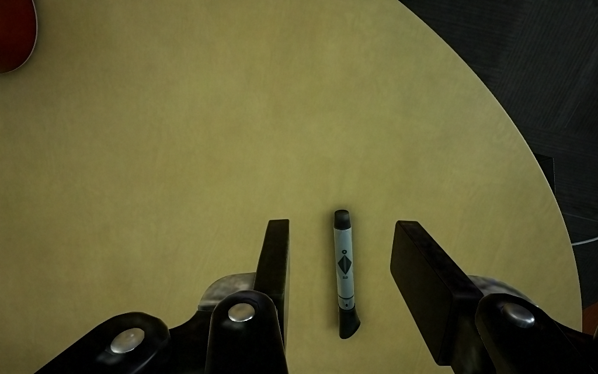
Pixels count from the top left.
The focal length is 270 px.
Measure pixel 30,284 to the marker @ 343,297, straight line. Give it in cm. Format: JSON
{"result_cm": 32.1}

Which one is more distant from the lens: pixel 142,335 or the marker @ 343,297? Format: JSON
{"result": "marker @ 343,297"}

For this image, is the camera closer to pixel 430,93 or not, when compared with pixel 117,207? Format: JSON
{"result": true}

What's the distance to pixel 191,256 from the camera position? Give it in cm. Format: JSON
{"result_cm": 25.7}

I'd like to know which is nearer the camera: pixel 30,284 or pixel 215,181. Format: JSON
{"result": "pixel 215,181"}

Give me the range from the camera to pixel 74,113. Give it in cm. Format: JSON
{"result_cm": 21.5}

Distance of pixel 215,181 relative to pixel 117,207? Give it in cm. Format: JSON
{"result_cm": 9.7}

